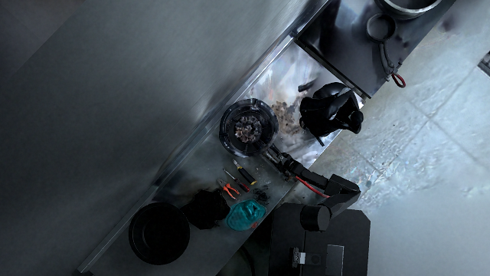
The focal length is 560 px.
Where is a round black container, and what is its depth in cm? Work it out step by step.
Position in the image: (157, 227)
Edge pixels: (159, 202), (159, 265)
Apparent size = 265 − 202 = 63 px
Real size ≈ 35.4 cm
Depth = focal length × real size / apparent size = 560 × 35.4 / 63 = 314.7 cm
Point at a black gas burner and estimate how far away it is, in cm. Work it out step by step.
Position in the image: (244, 133)
Edge pixels: (219, 123), (277, 132)
Apparent size = √((277 − 219)² + (132 − 123)²) = 59 px
Real size ≈ 34.0 cm
Depth = focal length × real size / apparent size = 560 × 34.0 / 59 = 322.7 cm
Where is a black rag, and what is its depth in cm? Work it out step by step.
Position in the image: (214, 205)
Edge pixels: (191, 223), (222, 195)
Apparent size = √((222 − 191)² + (223 − 195)²) = 42 px
Real size ≈ 24.4 cm
Depth = focal length × real size / apparent size = 560 × 24.4 / 42 = 325.3 cm
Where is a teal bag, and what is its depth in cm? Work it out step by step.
Position in the image: (240, 222)
Edge pixels: (230, 227), (258, 203)
Apparent size = √((258 − 230)² + (227 − 203)²) = 37 px
Real size ≈ 21.9 cm
Depth = focal length × real size / apparent size = 560 × 21.9 / 37 = 331.5 cm
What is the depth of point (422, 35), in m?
3.500
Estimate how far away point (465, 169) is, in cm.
380.3
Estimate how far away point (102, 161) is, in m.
2.227
